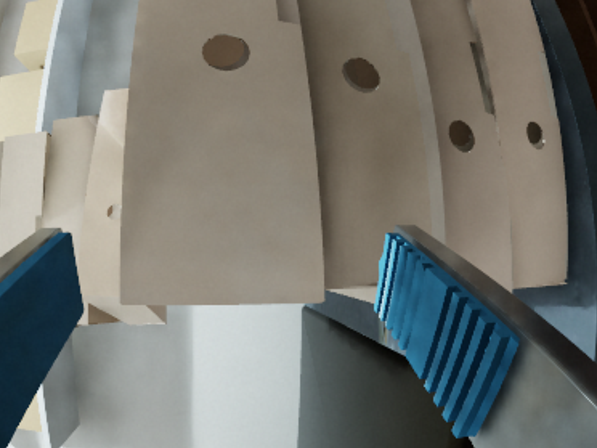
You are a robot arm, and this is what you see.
Operator: Camera-to-surface at <231, 267> range?
Robot: approximately 10.5cm
Operator: Work out how far the surface at <263, 346> is from the camera's viewpoint.
Robot: approximately 111.1cm
Operator: Please tell me the depth of the surface at <560, 288> as seen from the camera.
Robot: approximately 19.7cm
Operator: Of the surface at <341, 392> and the surface at <159, 219>, is the latter farther from the camera?
Robot: nope
Operator: Looking at this photo, is the surface at <369, 354> farther from the camera than the surface at <137, 365>?
Robot: nope
Operator: how far is the surface at <159, 219> from the surface at <341, 392> in real life
Robot: approximately 68.2cm
Operator: how far is it the surface at <560, 288> to the surface at <231, 267>
Robot: approximately 20.8cm
